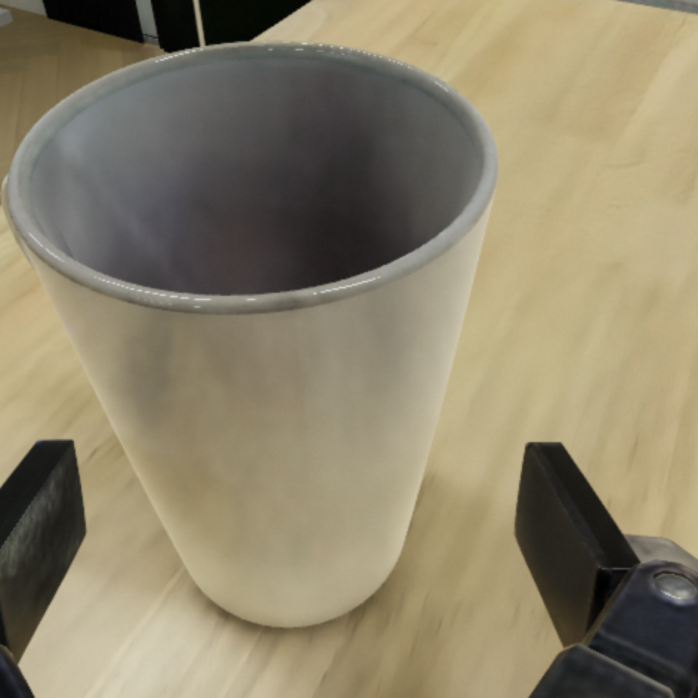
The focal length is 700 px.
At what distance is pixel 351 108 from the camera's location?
0.15 metres

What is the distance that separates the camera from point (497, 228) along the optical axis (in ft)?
1.02

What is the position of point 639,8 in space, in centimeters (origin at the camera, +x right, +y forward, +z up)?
(20.0, 48.0, 23.5)

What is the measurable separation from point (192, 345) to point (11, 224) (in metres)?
0.10

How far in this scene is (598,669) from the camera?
0.07m

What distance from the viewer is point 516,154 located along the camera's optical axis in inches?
13.89

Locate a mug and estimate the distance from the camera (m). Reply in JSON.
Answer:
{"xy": [299, 330], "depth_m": 0.097}

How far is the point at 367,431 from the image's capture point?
0.12 meters

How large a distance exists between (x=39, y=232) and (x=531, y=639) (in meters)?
0.16

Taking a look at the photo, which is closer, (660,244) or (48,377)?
(48,377)

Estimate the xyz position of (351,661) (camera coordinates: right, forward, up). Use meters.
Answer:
(0.000, 0.186, -0.082)

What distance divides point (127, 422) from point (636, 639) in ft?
0.28

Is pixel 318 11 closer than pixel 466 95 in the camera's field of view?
No

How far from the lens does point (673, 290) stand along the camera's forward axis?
0.28 m

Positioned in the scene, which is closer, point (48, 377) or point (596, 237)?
point (48, 377)

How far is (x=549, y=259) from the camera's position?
297 millimetres

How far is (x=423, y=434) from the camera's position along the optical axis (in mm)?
144

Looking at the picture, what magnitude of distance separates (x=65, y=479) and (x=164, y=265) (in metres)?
0.06
